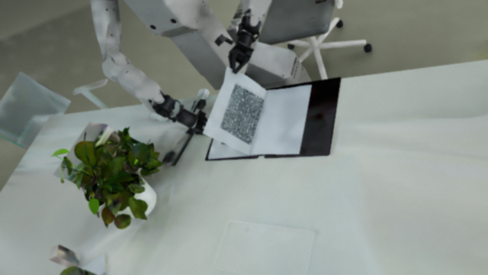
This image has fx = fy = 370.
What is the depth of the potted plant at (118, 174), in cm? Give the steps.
True span ≈ 27.6 cm
Endpoints: (84, 196), (154, 152)
Span in the image = √((154 - 84)² + (196 - 152)²) = 83 px
Distance = focal length × true span / span in the image = 370 × 27.6 / 83 = 123.0 cm
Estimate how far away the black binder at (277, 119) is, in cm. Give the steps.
True span ≈ 42.0 cm
Endpoints: (210, 113), (333, 124)
Span in the image = √((333 - 210)² + (124 - 113)²) = 123 px
Distance = focal length × true span / span in the image = 370 × 42.0 / 123 = 126.3 cm
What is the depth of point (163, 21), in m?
1.534
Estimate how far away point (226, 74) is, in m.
1.350
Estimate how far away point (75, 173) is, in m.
1.343
